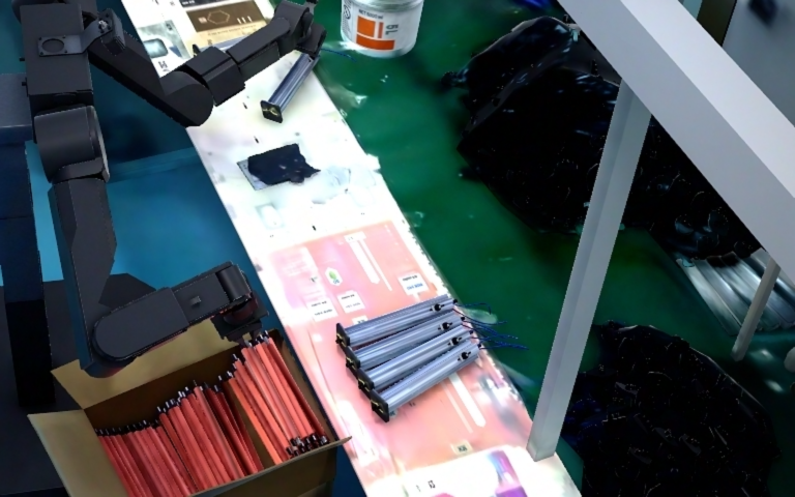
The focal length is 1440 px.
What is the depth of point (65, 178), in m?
2.49
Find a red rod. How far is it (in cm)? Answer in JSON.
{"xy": [266, 379], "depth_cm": 276.4}
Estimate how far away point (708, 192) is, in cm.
317.9
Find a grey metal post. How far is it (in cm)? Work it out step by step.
Pixel: (577, 309)
Edges: (572, 268), (604, 276)
Span in the image = sqrt((604 - 572)^2 + (276 - 268)^2) = 33 px
Actual span ≈ 5.3 cm
Distance = focal length * actual span / span in the image = 1440 * 5.3 / 33 = 231.3 cm
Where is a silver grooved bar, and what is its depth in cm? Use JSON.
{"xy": [394, 318], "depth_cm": 282.6}
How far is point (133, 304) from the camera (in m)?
2.45
